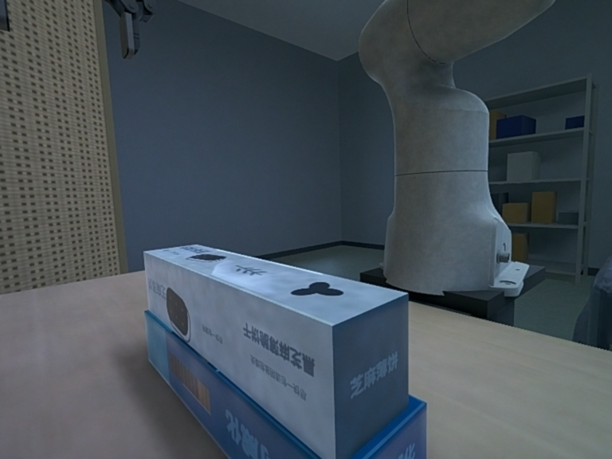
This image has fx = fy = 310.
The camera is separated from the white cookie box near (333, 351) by 0.10 m.
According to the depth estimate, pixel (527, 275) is 0.41 m from the camera.
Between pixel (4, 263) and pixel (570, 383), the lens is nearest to pixel (570, 383).
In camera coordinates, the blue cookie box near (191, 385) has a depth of 0.19 m.
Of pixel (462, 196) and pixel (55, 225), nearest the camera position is pixel (462, 196).
